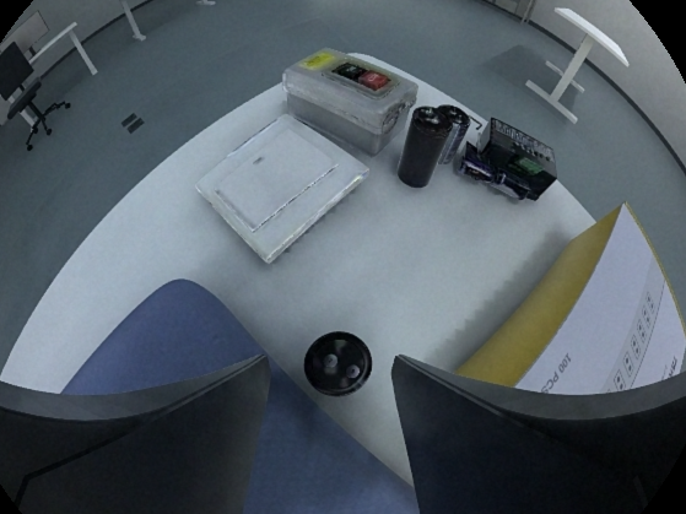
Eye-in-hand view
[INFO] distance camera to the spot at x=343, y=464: 10 centimetres
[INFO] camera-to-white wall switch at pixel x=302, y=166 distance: 18 centimetres
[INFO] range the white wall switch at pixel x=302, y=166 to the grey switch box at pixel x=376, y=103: 7 centimetres
